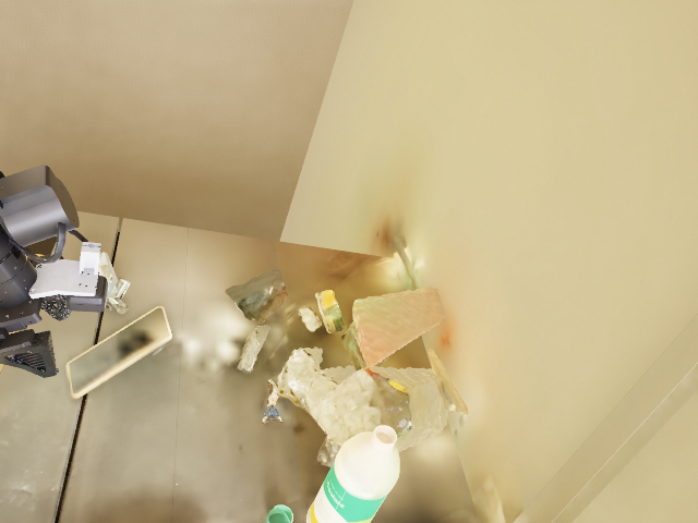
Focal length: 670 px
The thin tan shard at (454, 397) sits 122 cm from the camera.
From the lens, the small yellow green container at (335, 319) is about 136 cm away.
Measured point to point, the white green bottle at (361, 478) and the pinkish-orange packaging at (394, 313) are 41 cm apart.
